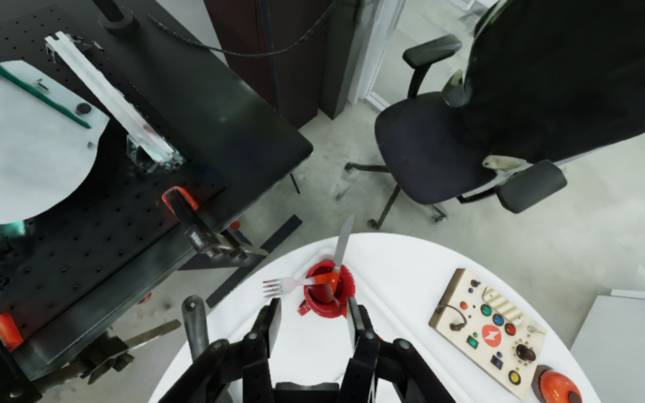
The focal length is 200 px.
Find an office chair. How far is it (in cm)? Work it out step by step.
Pixel: (542, 102)
Edge pixels: (486, 11), (509, 210)
Size in the image = √((509 - 486)² + (210 - 11)²) = 200 px
Real size ≈ 66.2 cm
Distance from the camera = focal length · real size / size in the image = 200 · 66.2 / 200 = 66.2 cm
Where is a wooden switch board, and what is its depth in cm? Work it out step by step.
Pixel: (519, 347)
Edge pixels: (470, 360), (514, 304)
Size in the image = √((514 - 470)² + (360 - 304)²) = 71 px
Real size ≈ 14.9 cm
Distance from the camera = focal length · real size / size in the image = 200 · 14.9 / 71 = 42.0 cm
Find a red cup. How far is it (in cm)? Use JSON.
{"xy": [308, 303], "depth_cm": 32.7}
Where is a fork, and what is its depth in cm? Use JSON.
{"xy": [287, 287], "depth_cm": 30.5}
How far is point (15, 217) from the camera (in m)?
0.198
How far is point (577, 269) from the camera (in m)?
1.249
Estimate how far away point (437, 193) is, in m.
0.783
